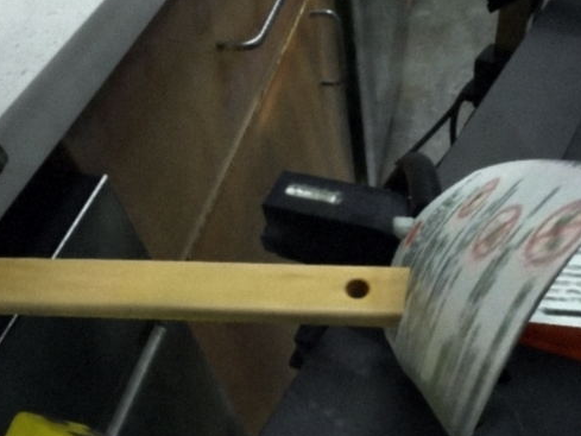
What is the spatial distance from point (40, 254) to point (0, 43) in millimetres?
100

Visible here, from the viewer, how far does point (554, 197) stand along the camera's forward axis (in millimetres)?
81

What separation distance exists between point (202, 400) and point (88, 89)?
9.98 inches

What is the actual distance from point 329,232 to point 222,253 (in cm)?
30.8

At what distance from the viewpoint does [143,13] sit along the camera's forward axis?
29.1cm

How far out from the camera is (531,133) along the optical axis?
24.9cm

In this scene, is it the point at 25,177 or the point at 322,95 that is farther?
the point at 322,95

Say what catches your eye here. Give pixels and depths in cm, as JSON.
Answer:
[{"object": "spatula", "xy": [60, 280], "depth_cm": 14.2}]

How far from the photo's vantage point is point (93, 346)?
273 mm

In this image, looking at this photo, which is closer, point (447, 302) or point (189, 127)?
point (447, 302)

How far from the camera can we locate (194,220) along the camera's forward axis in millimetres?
419

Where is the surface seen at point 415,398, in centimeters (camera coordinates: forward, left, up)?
(18.4, -4.0, -5.8)

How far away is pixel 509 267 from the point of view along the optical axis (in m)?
0.078

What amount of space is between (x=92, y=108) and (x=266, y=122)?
27.4 centimetres

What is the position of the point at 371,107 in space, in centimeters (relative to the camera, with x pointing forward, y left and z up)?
(99.3, -14.5, 19.9)

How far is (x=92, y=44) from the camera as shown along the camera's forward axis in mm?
254

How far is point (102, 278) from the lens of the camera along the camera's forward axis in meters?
0.140

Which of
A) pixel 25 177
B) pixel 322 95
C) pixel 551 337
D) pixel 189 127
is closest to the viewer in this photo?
pixel 551 337
